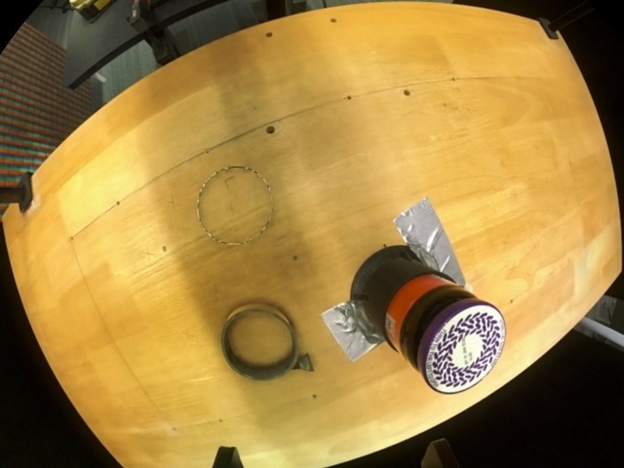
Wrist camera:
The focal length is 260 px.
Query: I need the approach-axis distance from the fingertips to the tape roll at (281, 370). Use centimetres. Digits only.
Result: 14.2
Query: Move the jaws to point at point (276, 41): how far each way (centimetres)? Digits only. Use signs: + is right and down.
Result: (-5.3, -29.4)
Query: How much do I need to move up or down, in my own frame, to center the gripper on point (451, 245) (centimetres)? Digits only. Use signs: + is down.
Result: -5.7
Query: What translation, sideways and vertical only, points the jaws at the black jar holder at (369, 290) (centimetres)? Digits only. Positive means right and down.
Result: (4.3, -1.9)
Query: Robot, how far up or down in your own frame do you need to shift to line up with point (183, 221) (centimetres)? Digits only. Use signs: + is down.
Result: -8.5
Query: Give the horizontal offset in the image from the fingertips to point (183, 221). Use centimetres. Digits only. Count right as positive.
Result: -14.7
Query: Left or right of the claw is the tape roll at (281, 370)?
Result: left
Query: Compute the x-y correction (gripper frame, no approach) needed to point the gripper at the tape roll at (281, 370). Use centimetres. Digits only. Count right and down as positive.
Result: (-4.4, 7.0)
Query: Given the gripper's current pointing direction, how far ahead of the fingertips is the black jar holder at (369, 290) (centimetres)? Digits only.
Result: 15.2
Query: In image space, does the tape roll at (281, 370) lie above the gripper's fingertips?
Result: yes
